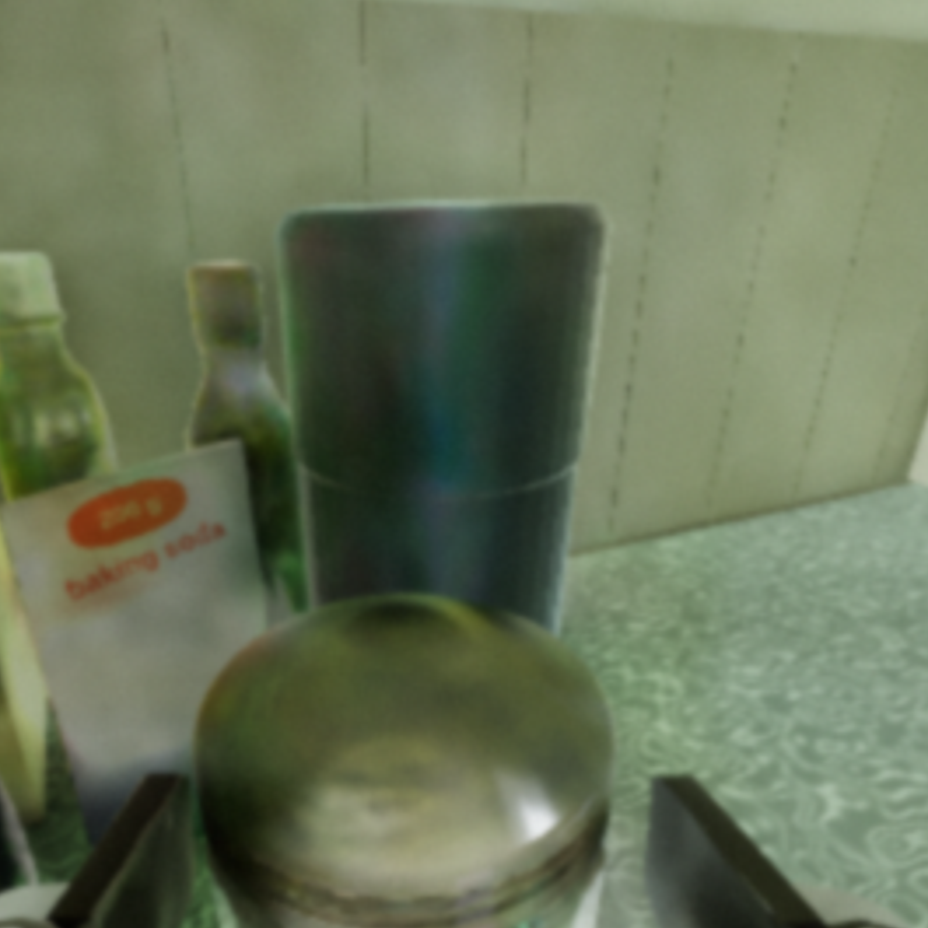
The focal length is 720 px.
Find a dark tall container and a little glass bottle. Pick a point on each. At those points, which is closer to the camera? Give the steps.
Dark tall container: at (464, 481), depth ≈ 17.7 cm
Little glass bottle: at (43, 425), depth ≈ 24.5 cm
Compare the depths: 17.7 < 24.5
Closer to the camera: dark tall container
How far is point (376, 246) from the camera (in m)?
0.156
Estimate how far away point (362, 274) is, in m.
0.160
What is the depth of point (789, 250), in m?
0.425
